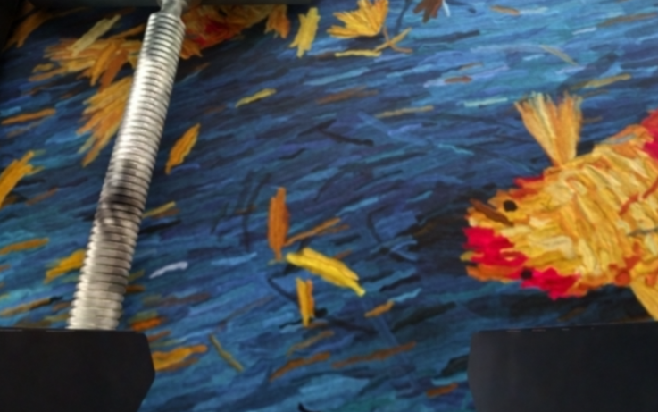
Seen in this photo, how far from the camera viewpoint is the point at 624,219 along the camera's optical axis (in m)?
0.18

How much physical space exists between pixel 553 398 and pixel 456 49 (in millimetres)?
197

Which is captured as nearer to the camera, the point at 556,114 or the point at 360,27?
the point at 556,114

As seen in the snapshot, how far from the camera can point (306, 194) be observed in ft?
0.65

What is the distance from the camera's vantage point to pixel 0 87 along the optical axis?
8.91 inches

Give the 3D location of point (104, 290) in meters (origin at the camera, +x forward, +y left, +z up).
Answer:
(0.169, 0.082, -0.031)

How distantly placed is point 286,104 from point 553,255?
139 millimetres

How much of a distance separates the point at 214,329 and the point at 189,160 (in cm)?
7.7

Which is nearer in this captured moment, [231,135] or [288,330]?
[288,330]

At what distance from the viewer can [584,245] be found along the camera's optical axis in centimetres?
18.1

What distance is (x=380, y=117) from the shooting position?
0.678ft

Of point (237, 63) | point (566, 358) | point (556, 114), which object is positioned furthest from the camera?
point (237, 63)

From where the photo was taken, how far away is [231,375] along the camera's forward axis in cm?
17.5

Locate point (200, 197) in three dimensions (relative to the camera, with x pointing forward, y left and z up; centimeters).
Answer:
(20.0, 5.7, 0.4)

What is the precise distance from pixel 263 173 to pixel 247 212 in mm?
19

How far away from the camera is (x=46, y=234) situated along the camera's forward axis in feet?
0.66

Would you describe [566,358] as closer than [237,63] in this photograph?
Yes

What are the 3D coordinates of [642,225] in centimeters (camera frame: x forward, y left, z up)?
(18.1, -13.6, -0.8)

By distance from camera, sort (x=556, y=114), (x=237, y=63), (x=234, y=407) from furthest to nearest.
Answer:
(x=237, y=63), (x=556, y=114), (x=234, y=407)

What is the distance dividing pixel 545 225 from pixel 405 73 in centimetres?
9.7

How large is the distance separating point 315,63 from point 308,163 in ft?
0.18

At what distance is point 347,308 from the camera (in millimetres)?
180

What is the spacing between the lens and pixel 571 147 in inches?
7.67
